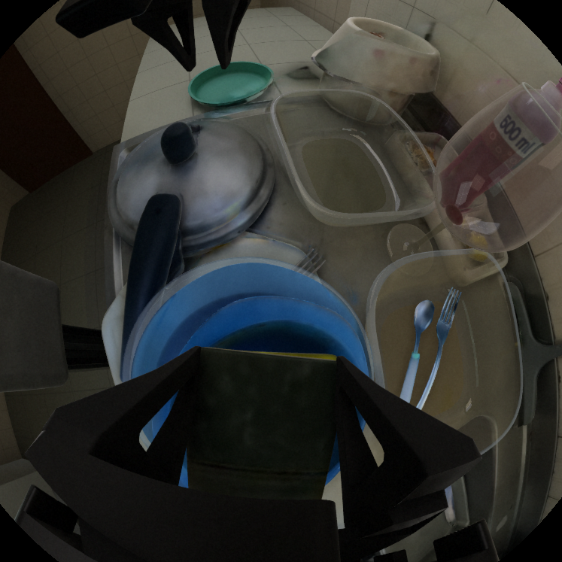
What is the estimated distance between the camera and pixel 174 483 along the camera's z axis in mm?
69

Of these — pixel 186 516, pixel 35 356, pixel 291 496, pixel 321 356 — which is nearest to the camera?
pixel 186 516

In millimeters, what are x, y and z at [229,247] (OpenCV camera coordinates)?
(-58, -38, 271)

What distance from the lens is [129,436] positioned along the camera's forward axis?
1.88 inches

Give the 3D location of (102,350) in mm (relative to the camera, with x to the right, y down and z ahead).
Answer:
(-464, 183, 505)

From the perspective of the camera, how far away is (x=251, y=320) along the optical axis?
6.29 inches

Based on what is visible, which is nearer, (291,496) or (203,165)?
(291,496)

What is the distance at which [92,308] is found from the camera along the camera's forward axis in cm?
114.8

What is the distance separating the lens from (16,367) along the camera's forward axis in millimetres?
155

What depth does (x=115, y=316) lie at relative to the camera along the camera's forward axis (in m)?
0.243

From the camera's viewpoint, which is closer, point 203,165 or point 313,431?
point 313,431

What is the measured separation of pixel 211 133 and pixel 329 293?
10.23 inches

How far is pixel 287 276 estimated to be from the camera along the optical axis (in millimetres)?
205

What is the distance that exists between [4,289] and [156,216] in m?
0.237

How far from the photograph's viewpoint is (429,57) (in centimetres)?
19.2

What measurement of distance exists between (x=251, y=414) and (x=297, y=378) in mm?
28

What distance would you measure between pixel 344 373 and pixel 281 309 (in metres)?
0.078
